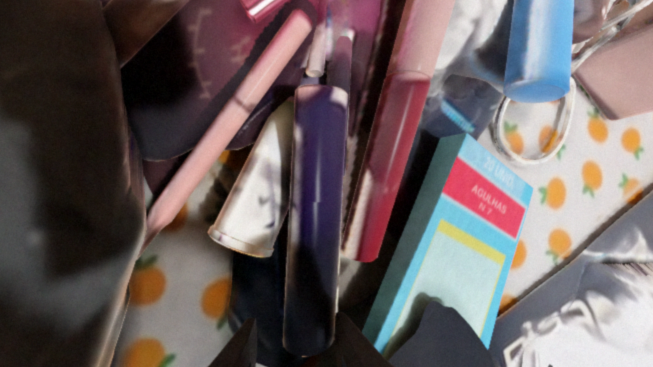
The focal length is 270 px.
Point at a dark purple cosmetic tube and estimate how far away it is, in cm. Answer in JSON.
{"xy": [321, 244], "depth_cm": 9.2}
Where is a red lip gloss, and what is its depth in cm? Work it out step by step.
Pixel: (362, 223)
Edge pixels: (356, 260), (410, 71)
Apparent span = sqrt((410 - 356)^2 + (260 - 71)^2) = 197 px
Physical span ≈ 7.2 cm
Depth = focal length * physical span / apparent span = 270 * 7.2 / 197 = 9.9 cm
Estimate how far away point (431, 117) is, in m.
0.130
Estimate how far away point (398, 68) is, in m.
0.091
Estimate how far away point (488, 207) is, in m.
0.122
